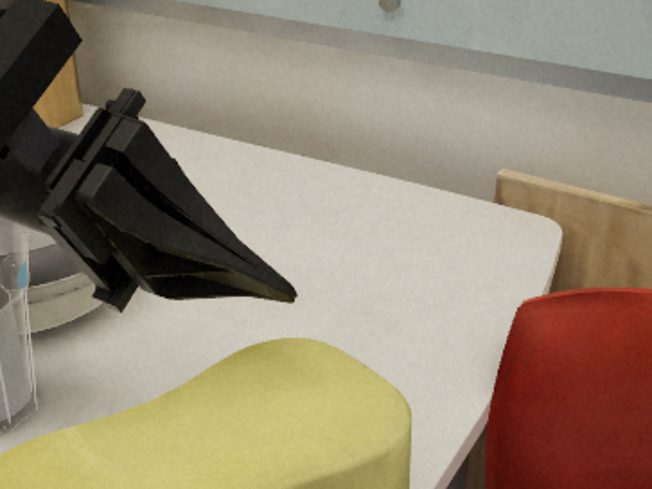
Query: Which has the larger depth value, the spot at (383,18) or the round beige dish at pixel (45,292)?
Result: spot at (383,18)
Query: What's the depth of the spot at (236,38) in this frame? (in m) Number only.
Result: 1.208
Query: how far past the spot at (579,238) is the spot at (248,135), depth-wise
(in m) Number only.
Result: 0.251
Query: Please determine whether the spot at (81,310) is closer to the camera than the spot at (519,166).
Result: Yes.
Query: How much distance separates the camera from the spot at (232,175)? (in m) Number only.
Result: 1.113
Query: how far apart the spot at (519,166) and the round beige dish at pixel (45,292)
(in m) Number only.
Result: 0.555
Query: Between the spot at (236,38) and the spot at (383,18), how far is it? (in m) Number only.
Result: 0.234
